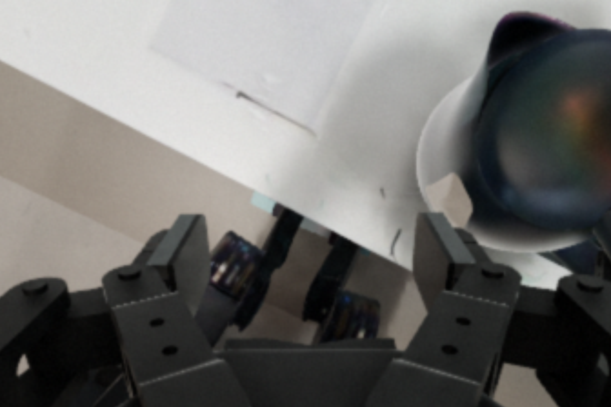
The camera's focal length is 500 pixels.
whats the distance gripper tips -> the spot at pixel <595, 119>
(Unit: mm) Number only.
217
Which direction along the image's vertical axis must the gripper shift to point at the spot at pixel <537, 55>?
up
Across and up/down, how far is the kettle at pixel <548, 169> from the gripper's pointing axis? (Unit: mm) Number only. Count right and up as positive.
(+136, -17)
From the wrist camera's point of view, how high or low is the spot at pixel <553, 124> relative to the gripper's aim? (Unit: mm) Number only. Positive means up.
+7
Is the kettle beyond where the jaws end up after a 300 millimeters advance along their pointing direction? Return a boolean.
false
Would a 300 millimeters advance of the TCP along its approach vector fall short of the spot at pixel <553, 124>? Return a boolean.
false
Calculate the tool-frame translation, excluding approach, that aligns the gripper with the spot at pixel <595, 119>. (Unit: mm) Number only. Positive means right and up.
(+158, +10)
